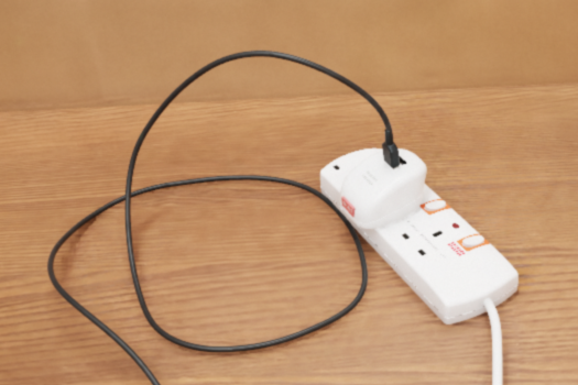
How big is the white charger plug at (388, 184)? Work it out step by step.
Actual span ≈ 7.5 cm
Edge pixels: (342, 208), (426, 166)
Span in the image = sqrt((426 - 342)^2 + (208 - 166)^2) = 94 px
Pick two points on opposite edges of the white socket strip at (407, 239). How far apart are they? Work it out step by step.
Actual span ≈ 7.1 cm
Edge pixels: (385, 261), (446, 204)
Span in the image = sqrt((446 - 385)^2 + (261 - 204)^2) = 83 px
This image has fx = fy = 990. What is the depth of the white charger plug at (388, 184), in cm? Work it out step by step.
Distance = focal length * actual span / span in the image = 990 * 7.5 / 94 = 79.0 cm
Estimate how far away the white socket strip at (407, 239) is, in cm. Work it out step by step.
Distance = focal length * actual span / span in the image = 990 * 7.1 / 83 = 84.7 cm
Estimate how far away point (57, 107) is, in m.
0.97
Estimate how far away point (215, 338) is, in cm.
73.8
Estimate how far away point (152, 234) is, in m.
0.83
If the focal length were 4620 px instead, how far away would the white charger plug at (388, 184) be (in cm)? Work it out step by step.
Distance = focal length * actual span / span in the image = 4620 * 7.5 / 94 = 368.6 cm
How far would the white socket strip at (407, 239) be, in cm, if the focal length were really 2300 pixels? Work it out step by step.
Distance = focal length * actual span / span in the image = 2300 * 7.1 / 83 = 196.7 cm
